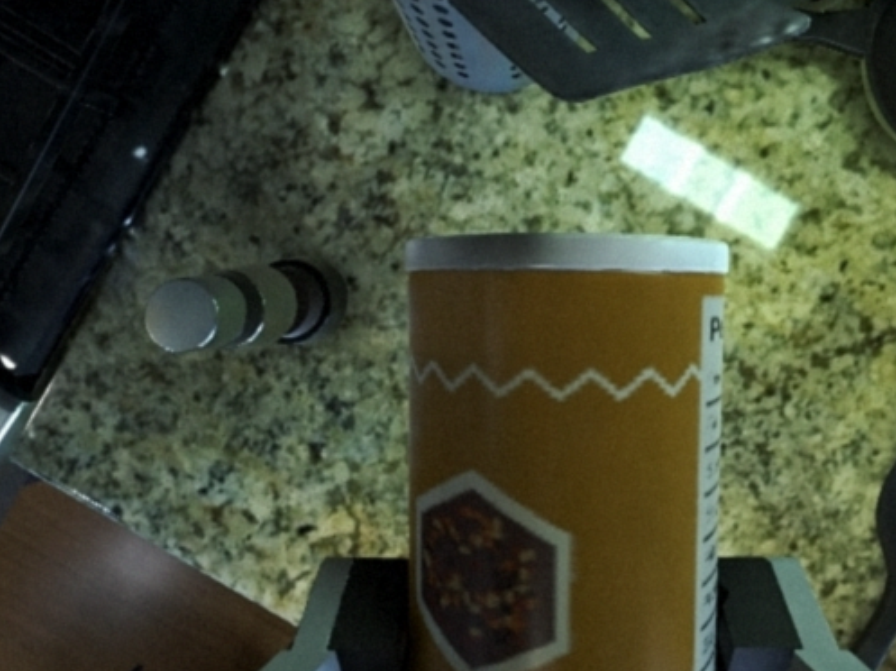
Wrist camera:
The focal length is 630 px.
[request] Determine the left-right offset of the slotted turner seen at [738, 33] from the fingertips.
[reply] right by 1.9 inches
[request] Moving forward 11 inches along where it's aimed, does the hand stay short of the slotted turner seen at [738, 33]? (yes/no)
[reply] no
